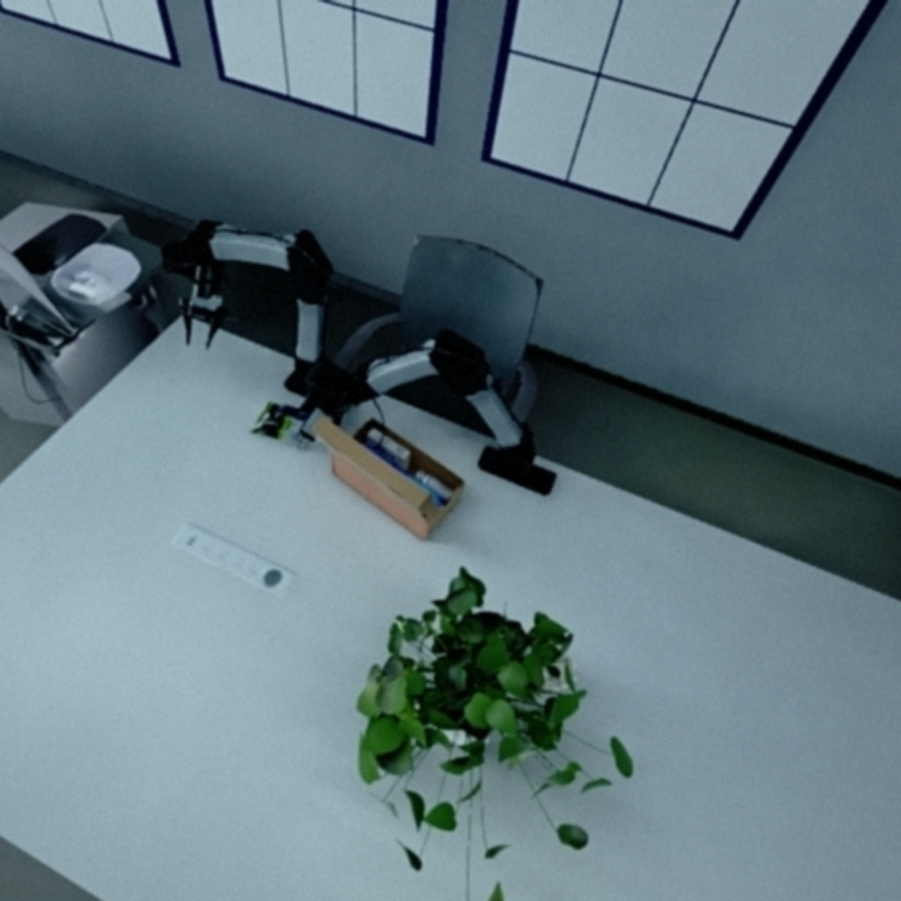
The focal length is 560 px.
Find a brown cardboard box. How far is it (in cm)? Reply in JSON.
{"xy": [375, 469], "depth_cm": 114.5}
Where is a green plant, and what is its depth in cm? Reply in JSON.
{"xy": [490, 646], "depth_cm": 93.3}
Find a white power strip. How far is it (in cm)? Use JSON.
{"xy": [257, 570], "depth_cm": 125.0}
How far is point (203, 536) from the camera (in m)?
1.285
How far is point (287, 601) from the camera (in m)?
1.217
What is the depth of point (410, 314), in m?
1.986
